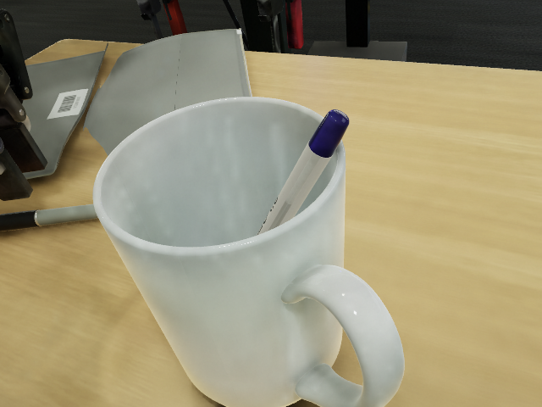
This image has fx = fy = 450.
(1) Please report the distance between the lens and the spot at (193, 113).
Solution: 0.192 m.
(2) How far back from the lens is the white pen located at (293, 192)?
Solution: 0.165 m.
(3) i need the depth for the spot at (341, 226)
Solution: 0.161 m.
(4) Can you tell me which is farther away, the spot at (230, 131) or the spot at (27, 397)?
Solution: The spot at (27, 397).
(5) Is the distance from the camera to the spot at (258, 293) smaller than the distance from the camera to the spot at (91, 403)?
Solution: Yes.
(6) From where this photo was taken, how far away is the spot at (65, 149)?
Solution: 0.415 m.
